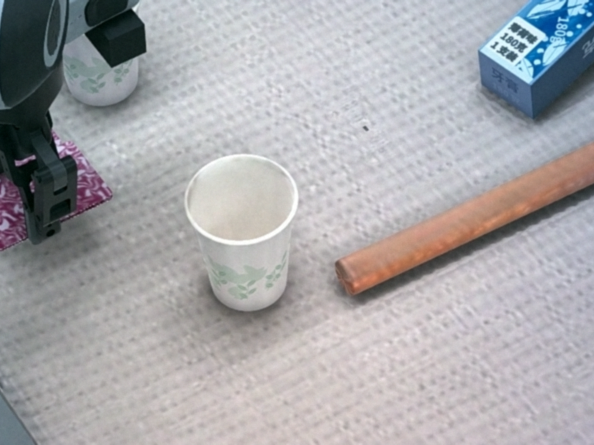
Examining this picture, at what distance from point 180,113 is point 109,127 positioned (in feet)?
0.166

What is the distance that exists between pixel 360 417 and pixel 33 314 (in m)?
0.231

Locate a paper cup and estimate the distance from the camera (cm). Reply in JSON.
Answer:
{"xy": [249, 205], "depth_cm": 163.1}

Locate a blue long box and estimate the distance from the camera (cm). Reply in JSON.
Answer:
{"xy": [560, 35], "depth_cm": 170.6}

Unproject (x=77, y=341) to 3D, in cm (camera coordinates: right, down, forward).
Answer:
(-14.3, 7.7, 162.5)

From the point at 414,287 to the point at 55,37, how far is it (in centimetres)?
35.8

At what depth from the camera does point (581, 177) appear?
166.4cm

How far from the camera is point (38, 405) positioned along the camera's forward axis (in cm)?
159.5

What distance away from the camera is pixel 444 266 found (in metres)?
1.649

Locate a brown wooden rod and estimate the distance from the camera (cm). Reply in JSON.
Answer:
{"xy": [352, 272], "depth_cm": 161.8}

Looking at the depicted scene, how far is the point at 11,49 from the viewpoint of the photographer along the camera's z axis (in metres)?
1.346

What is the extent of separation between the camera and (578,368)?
1.596m

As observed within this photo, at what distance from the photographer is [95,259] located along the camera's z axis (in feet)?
5.462

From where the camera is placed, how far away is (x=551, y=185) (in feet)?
5.439

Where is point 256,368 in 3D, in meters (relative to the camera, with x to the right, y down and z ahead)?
(-0.026, 0.094, 1.606)

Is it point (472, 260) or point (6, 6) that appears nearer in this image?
point (6, 6)

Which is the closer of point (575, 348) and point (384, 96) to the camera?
point (575, 348)

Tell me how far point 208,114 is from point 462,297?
0.235m

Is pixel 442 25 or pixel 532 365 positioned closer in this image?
pixel 532 365

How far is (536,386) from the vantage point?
158.8 cm
